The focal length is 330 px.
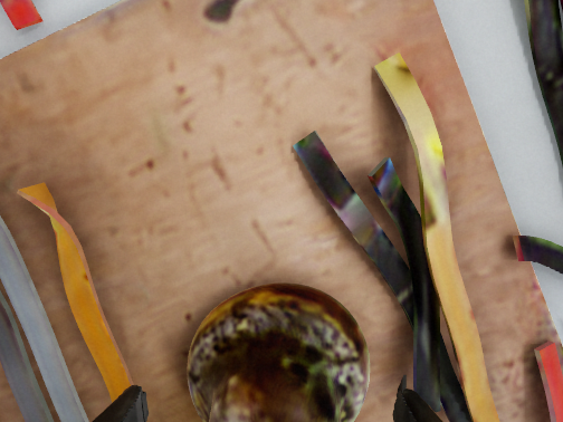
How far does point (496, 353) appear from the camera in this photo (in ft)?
0.416

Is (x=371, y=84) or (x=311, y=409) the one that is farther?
(x=371, y=84)

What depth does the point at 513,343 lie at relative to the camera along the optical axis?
126 mm

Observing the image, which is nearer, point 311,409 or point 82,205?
point 311,409

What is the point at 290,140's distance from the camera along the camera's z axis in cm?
11.3

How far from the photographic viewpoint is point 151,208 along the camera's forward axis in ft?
0.384

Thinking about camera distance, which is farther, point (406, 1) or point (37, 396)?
point (37, 396)

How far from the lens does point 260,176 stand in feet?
0.377

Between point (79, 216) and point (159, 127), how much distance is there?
0.042 meters

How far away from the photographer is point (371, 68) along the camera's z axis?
0.356 ft

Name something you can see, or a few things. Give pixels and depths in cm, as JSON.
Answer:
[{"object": "mottled bell-shaped ornament", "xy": [280, 386], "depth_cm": 8.6}]

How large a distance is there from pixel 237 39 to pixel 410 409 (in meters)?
0.115

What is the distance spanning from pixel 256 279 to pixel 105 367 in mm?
63

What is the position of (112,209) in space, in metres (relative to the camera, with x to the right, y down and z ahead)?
(-0.059, -0.001, 0.117)

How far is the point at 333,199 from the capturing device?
110 mm

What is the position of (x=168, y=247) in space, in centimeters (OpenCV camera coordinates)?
(-4.0, 1.2, 12.0)

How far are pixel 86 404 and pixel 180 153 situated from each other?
0.102 meters

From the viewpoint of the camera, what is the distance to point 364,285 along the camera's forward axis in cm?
12.2
